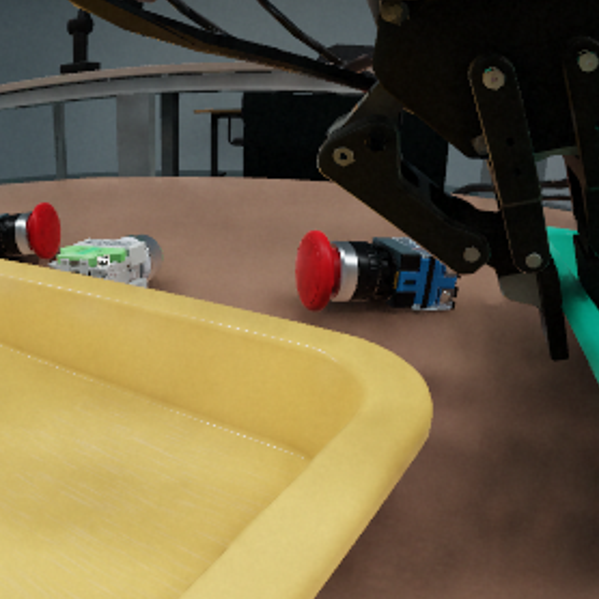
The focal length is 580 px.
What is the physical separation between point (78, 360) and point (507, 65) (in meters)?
0.17

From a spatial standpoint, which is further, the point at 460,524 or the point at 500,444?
the point at 500,444

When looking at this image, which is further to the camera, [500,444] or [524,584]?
[500,444]

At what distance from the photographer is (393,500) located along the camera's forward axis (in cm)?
15.1

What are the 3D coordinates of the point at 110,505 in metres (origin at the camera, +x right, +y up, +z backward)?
(-0.051, -0.053, -0.141)

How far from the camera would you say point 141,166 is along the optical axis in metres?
1.22

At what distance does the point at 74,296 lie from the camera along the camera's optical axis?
21.0 centimetres

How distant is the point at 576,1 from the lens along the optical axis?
0.13 meters

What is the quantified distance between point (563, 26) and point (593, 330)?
0.269 ft

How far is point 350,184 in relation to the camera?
0.532ft

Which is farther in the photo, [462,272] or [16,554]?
[462,272]

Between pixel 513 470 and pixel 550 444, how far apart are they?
24 mm

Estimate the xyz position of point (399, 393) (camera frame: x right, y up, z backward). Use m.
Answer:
(0.024, -0.022, -0.138)

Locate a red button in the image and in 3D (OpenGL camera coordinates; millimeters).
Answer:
[29,231], at (-181, 52, -365)

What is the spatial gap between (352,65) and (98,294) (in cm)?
11.9

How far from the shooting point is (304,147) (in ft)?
6.30

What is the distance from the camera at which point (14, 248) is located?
36.7cm

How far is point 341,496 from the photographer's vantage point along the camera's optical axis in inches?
3.94
